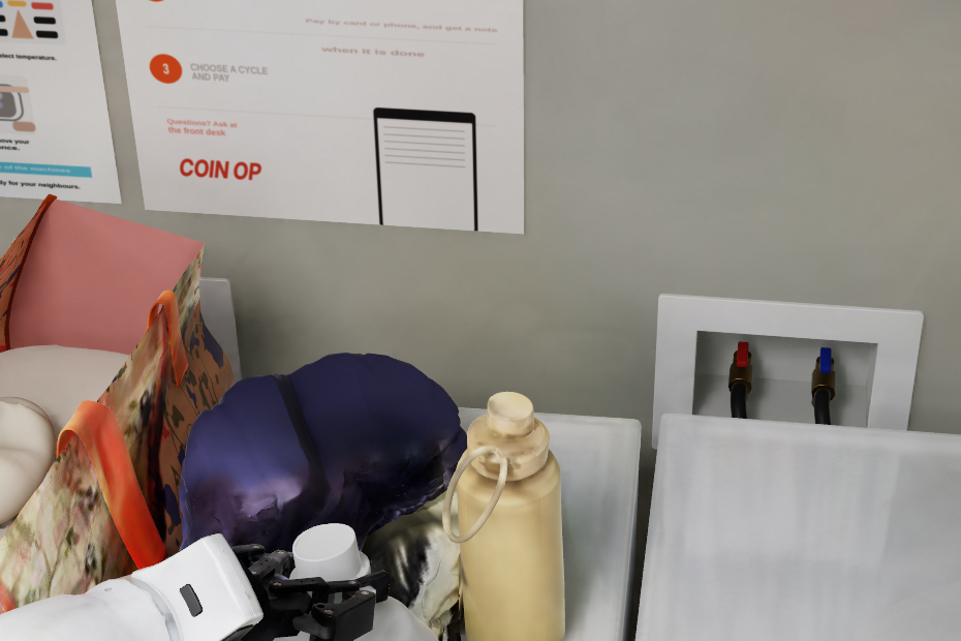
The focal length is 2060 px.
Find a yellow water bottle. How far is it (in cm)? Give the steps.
Location: (520, 580)
Opposite edges: (461, 560), (563, 556)
Apparent size = sqrt((563 - 461)**2 + (560 - 556)**2) = 102 px
Real size ~ 8.9 cm
Distance = focal length * real size / apparent size = 2060 * 8.9 / 102 = 179.7 cm
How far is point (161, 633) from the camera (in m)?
1.306
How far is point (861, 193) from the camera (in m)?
2.067
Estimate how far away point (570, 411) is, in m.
2.302
